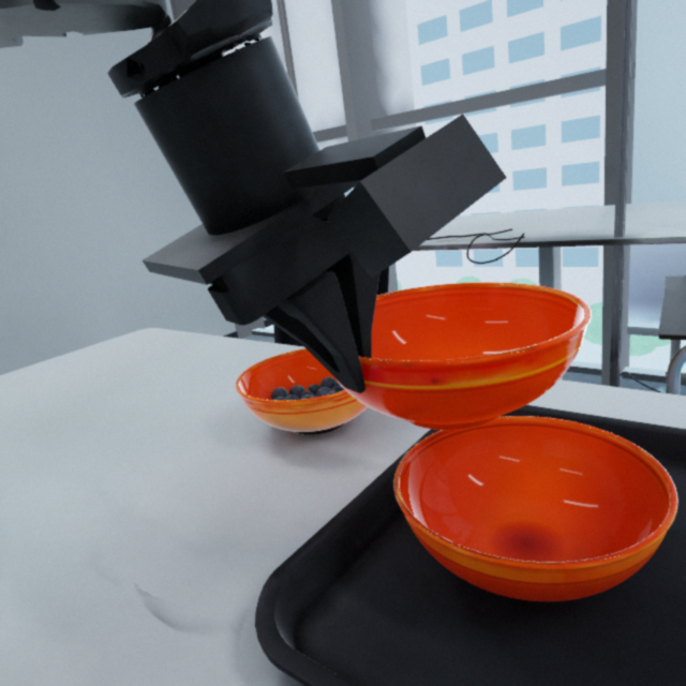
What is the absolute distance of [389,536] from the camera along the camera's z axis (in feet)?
1.191

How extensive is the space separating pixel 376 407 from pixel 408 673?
13.1 centimetres

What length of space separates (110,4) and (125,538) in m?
0.363

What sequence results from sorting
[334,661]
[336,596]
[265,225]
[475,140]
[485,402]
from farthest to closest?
[336,596] → [334,661] → [485,402] → [265,225] → [475,140]

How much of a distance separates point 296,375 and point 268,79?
1.452 feet

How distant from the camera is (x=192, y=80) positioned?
17.5 centimetres

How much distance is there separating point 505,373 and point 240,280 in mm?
125

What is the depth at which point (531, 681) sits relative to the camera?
0.251 m

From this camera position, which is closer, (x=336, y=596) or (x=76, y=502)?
(x=336, y=596)

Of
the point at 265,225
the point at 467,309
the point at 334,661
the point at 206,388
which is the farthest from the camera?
the point at 206,388

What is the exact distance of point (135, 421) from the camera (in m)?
0.624

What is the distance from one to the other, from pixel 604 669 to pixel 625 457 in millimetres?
126

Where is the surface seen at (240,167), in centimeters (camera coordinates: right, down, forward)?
(-3.7, -6.2, 18.9)

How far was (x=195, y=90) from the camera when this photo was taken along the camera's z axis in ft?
0.580

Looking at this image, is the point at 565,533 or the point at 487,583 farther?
the point at 565,533

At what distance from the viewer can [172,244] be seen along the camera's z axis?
0.756 ft

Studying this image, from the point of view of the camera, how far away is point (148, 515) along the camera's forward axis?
433mm

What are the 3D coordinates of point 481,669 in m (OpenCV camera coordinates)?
(0.068, 0.160, 0.260)

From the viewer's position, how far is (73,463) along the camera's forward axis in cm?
54.1

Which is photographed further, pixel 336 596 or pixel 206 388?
pixel 206 388

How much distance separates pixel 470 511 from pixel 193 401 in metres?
0.410

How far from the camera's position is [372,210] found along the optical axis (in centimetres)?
13.8

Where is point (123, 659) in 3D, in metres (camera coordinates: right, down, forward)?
(-0.123, 0.178, 0.298)
